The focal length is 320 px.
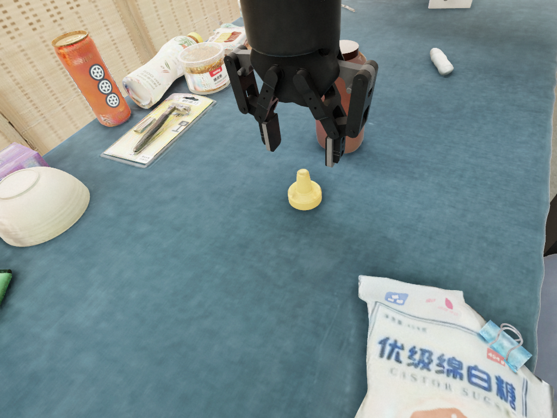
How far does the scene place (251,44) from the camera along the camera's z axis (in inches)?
9.68

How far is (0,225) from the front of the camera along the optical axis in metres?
0.396

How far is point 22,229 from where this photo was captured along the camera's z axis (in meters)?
0.397

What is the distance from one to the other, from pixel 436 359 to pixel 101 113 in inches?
23.45

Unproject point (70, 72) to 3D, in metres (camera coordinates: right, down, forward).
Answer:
(-0.325, -0.213, 0.502)

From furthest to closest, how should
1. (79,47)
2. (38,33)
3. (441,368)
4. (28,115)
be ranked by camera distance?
(28,115)
(38,33)
(79,47)
(441,368)

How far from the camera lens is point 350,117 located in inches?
10.76

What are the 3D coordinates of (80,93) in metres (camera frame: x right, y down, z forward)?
(-0.668, -0.389, 1.083)

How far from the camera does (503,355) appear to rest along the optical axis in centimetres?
24.0

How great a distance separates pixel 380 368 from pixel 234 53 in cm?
28.8

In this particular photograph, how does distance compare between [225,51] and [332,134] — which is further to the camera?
[225,51]

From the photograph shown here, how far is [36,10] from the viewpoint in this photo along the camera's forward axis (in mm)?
912

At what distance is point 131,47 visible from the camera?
1147 millimetres

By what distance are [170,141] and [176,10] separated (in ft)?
3.129

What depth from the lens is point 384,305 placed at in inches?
10.50

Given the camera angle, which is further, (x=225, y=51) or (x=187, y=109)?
(x=225, y=51)

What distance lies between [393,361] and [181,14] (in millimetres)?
1383
